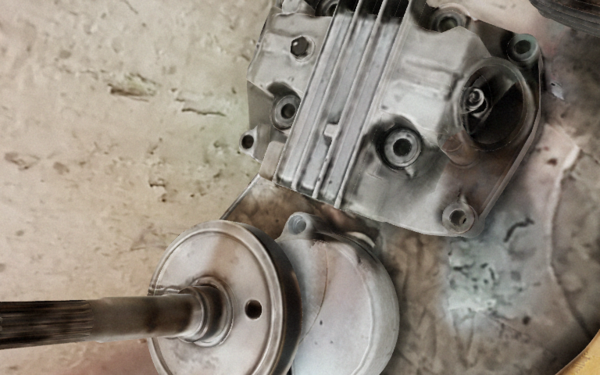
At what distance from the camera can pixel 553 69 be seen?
0.257m

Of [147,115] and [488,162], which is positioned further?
[147,115]

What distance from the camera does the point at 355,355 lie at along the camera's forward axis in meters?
0.251

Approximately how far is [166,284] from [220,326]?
5.1 cm

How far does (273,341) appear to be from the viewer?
0.250 metres

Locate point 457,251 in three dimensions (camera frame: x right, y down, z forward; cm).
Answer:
(8.0, 3.2, 26.6)

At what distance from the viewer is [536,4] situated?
0.216 m

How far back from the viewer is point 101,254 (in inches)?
16.14

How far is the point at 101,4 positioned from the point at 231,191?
21.9 centimetres

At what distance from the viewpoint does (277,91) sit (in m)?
0.278

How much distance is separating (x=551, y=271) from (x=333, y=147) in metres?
0.117

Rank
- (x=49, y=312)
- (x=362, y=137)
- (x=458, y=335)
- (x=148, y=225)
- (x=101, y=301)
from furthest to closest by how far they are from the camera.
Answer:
(x=148, y=225)
(x=458, y=335)
(x=362, y=137)
(x=101, y=301)
(x=49, y=312)

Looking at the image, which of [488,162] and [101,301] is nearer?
[101,301]

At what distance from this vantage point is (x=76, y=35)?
272 millimetres

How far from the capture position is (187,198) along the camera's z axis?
0.428 m

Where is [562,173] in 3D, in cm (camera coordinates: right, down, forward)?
(12.5, -0.7, 24.8)

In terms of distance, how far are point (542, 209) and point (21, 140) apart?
0.280 meters

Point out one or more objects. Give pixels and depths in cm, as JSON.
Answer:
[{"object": "silver disc", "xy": [212, 298], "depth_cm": 26.2}]
